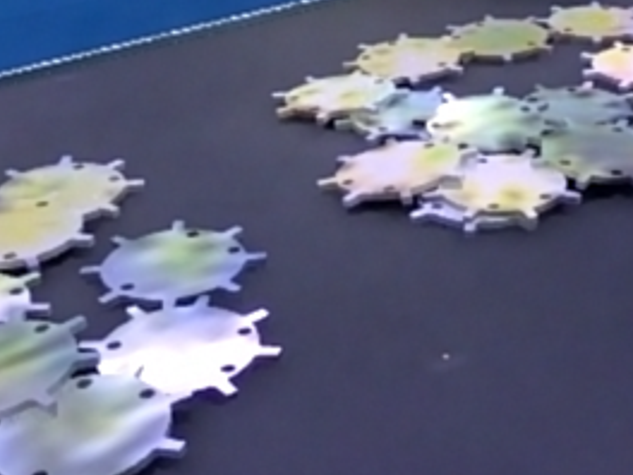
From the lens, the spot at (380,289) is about 30.8 cm away.
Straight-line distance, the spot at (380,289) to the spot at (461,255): 2.5 cm.
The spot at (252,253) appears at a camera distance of 32.9 cm.
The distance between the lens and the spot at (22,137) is 40.4 cm.
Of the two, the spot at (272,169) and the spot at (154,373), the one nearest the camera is the spot at (154,373).
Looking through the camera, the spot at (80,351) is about 29.1 cm away.
